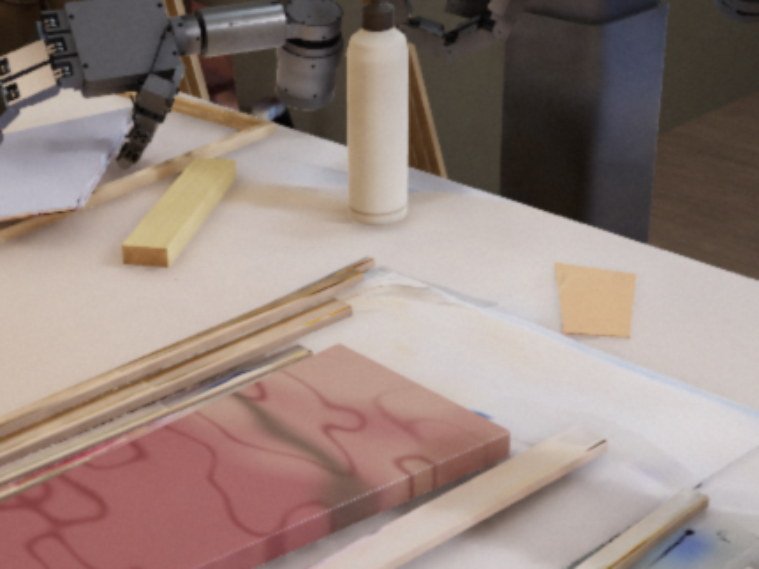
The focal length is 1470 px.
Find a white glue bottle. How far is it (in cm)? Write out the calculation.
Position in the image: (375, 108)
Edge pixels: (377, 31), (377, 225)
Span in pixels = 225 - 31 = 194 px
Real span ≈ 18.6 cm
Distance from the camera = focal length * real span / span in pixels = 1470 * 18.6 / 194 = 140.9 cm
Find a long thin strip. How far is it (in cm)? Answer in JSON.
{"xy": [567, 448], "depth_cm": 99.1}
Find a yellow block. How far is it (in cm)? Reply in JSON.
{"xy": [173, 206], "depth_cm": 143.7}
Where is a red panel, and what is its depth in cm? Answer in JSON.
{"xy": [259, 492], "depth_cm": 94.5}
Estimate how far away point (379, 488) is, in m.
0.942
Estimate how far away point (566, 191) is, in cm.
171.3
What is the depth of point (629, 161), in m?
1.724
